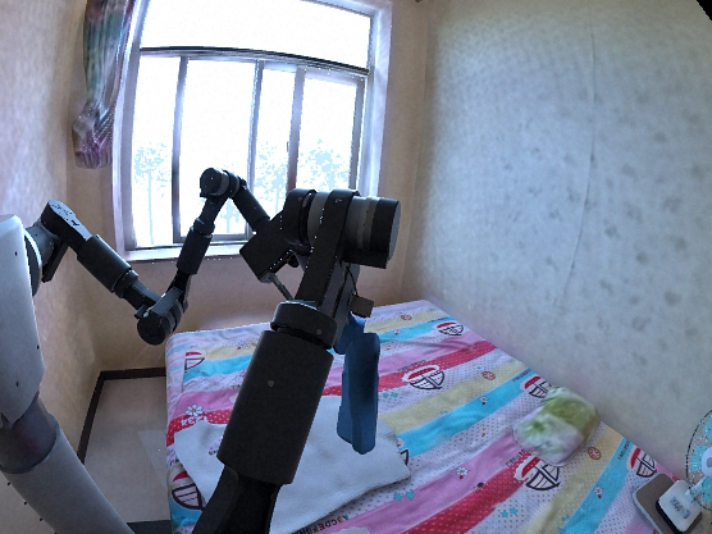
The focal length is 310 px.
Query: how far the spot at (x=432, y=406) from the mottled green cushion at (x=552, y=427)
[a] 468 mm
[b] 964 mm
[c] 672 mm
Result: a
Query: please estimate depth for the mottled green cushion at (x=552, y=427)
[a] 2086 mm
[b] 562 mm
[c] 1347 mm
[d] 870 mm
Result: d
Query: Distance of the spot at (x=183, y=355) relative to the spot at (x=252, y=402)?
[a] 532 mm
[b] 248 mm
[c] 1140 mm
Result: c
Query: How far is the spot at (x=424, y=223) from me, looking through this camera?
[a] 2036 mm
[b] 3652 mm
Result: a
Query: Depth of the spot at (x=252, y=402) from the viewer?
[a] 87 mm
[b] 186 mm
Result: b
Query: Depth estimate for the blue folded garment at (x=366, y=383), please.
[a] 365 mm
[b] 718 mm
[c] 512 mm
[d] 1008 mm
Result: c
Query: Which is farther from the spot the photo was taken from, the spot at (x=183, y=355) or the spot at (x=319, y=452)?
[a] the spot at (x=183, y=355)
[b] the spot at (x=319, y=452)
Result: a
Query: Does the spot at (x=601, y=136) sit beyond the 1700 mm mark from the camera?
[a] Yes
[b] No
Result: b
